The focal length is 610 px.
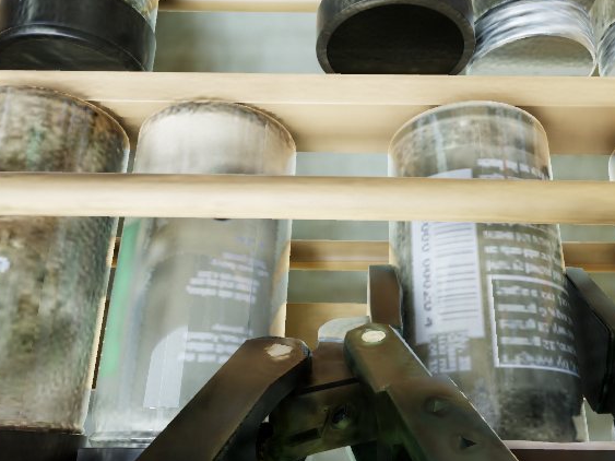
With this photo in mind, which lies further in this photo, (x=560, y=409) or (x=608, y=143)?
(x=608, y=143)

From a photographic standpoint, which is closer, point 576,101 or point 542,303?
point 542,303

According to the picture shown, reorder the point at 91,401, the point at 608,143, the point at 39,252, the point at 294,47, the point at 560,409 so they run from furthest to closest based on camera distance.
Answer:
the point at 294,47, the point at 91,401, the point at 608,143, the point at 39,252, the point at 560,409

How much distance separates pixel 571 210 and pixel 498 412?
47 mm

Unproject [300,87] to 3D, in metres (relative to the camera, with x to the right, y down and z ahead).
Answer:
(-0.002, -0.040, 0.172)

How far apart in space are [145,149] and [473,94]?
0.092 metres

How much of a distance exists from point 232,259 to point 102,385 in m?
0.042

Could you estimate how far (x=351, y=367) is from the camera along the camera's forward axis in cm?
11.6

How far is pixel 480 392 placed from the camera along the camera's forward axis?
0.127 metres

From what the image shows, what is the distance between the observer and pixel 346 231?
0.768 ft

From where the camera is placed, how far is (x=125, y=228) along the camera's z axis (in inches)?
6.52

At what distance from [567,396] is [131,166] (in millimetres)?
185

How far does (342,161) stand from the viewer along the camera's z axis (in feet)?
0.802

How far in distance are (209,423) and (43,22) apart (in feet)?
0.466

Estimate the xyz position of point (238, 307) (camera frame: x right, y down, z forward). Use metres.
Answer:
(-0.017, 0.019, 0.150)

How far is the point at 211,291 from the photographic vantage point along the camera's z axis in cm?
14.9

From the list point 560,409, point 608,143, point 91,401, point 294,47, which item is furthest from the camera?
point 294,47

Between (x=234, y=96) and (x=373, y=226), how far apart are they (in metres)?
0.084

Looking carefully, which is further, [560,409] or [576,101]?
[576,101]

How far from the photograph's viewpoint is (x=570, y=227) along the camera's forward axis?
228 mm

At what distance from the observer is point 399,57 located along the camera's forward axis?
19.1 centimetres

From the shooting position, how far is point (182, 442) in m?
0.091

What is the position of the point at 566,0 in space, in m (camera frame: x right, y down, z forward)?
(0.078, -0.069, 0.180)
